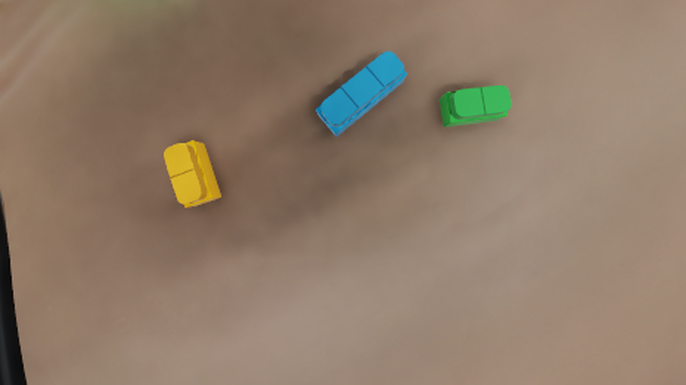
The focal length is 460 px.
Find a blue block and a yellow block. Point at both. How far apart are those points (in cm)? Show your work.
Blue block: pixel (357, 105), depth ~ 43.4 cm
Yellow block: pixel (196, 173), depth ~ 43.6 cm
Difference in the image plane ~ 16.9 cm
Depth difference = 43.6 - 43.4 = 0.2 cm
Total distance = sqrt(difference in the image plane**2 + depth difference**2) = sqrt(16.9**2 + 0.2**2) = 16.9 cm
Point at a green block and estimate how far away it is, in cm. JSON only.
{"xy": [480, 102], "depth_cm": 43.2}
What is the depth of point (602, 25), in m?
0.493
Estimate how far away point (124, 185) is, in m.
0.490
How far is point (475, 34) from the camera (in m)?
0.495
